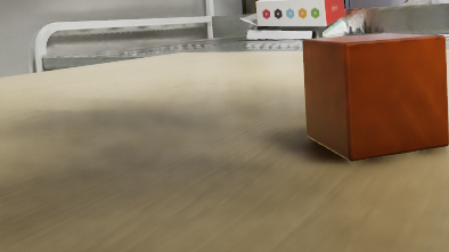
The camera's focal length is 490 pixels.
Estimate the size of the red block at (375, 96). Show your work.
Physical size ≈ 5.2 cm
Edge pixels: (305, 100), (447, 93)
Apparent size = √((447 − 305)² + (100 − 93)²) = 142 px
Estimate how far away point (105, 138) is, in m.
0.21
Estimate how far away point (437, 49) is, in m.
0.17
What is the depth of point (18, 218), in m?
0.13
